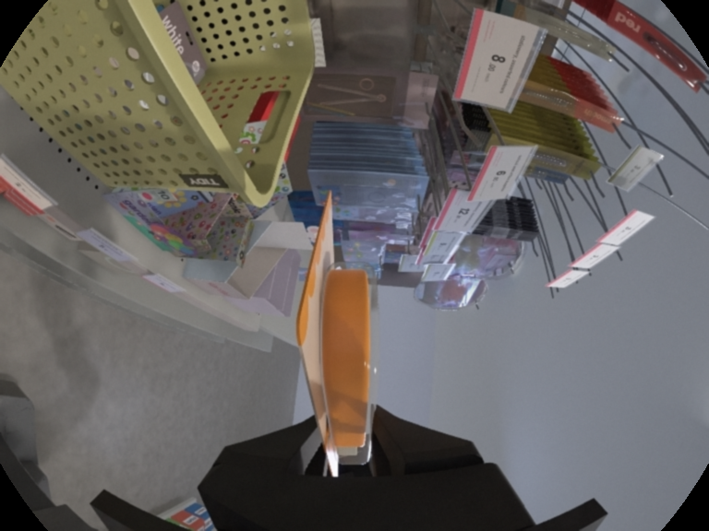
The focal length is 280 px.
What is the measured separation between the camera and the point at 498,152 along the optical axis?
0.211 m

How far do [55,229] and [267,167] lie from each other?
1.726 ft

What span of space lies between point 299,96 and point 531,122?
30.3 centimetres

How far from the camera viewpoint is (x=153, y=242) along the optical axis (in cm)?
33.0

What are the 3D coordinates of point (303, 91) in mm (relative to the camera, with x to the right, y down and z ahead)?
(-51, -174, 240)

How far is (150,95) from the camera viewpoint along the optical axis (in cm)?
9.3

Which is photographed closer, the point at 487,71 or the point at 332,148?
the point at 487,71

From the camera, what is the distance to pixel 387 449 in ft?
0.237

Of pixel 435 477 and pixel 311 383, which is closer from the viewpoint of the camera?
pixel 435 477

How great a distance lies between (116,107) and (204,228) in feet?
0.774

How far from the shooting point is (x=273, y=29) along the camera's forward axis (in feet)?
0.700

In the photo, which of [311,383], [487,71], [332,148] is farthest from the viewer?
[332,148]

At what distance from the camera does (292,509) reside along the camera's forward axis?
0.041m

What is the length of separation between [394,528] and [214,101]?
33.8 centimetres

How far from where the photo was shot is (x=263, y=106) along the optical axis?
30.7 cm

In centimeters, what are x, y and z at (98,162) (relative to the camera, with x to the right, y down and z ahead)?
(-21.3, -8.5, 15.1)

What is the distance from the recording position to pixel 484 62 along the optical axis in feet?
0.523
